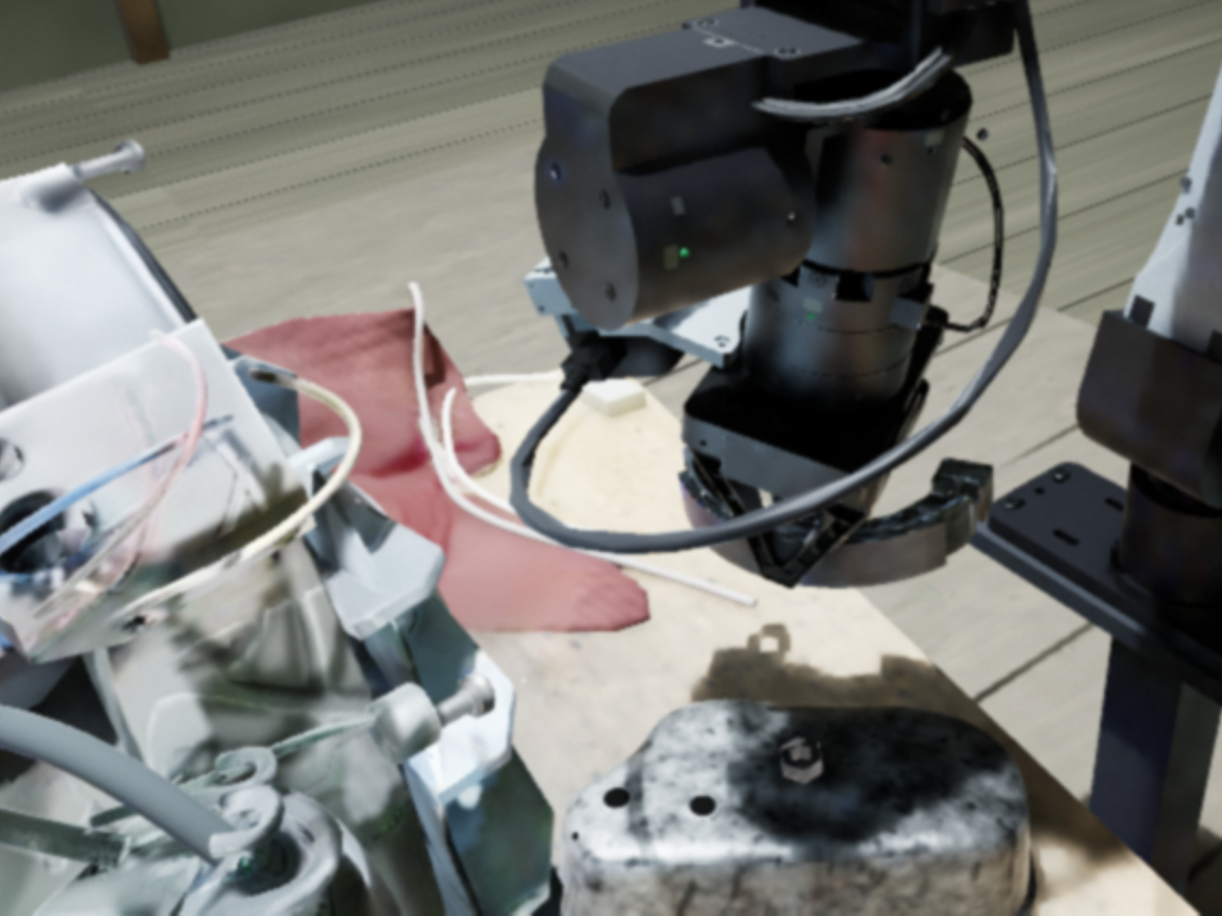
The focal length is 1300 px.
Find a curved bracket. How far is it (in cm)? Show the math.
Pixel: (921, 525)
Opposite edges: (847, 588), (992, 474)
Apparent span = sqrt((992 - 847)^2 + (588 - 474)^2) = 184 px
Actual span: about 7.4 cm
Depth = focal length * actual span / apparent span = 1300 * 7.4 / 184 = 52.3 cm
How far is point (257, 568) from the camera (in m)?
0.240
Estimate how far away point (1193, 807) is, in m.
0.704
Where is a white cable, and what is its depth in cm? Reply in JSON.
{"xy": [418, 382], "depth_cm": 79.4}
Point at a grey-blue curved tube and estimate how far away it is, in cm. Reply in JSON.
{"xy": [16, 735], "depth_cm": 18.1}
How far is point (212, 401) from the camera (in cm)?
24.3
